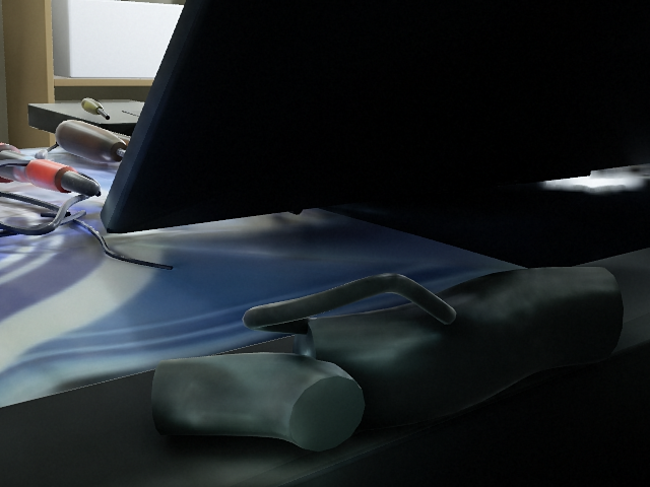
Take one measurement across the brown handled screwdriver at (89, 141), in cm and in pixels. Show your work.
Real span: about 3.1 cm
Edges: (84, 158), (95, 125)
Span in the image = sqrt((95 - 84)^2 + (158 - 125)^2) = 35 px
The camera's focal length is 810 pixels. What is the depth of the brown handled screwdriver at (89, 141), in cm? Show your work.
Depth = focal length * real span / span in the image = 810 * 3.1 / 35 = 71.7 cm
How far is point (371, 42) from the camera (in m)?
0.44
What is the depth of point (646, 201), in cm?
72.1
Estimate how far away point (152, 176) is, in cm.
44.5
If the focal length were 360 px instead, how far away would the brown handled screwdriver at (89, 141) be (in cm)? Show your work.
Depth = focal length * real span / span in the image = 360 * 3.1 / 35 = 31.9 cm
